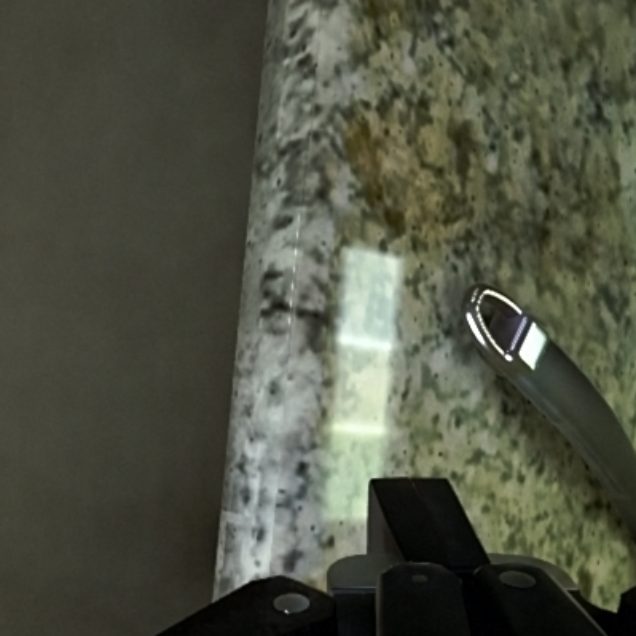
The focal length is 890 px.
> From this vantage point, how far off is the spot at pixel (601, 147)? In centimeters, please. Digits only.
40.1
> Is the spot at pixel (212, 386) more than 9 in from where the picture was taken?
yes
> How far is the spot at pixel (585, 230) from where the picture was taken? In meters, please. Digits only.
0.393
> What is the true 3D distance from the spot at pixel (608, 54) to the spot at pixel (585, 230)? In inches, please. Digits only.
3.0
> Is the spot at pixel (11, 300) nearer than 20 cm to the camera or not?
no
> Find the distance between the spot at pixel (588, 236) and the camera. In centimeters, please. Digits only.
39.5
